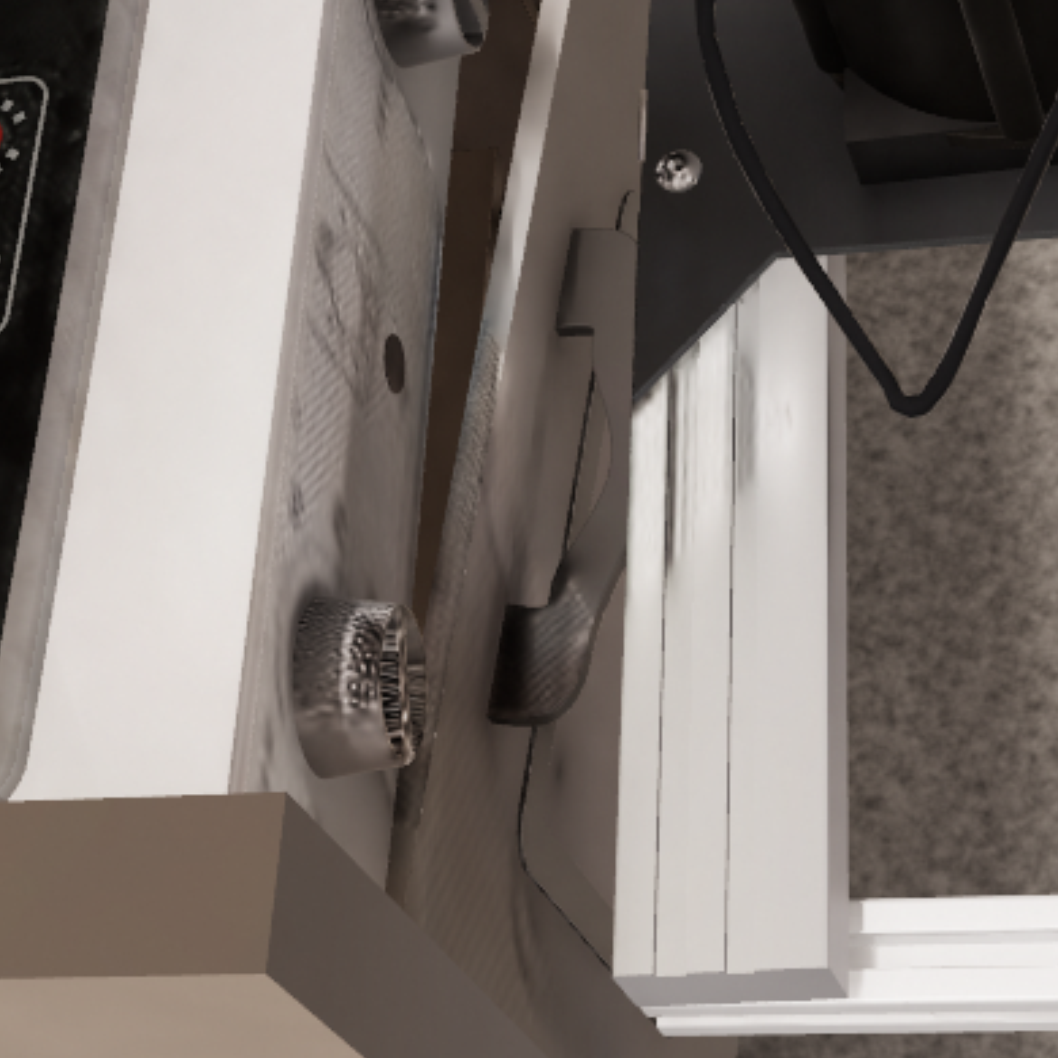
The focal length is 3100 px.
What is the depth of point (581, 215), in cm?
83.6
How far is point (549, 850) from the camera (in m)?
0.81
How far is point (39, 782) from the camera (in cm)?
61.4
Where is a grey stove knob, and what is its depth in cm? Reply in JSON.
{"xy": [335, 712], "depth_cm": 65.9}
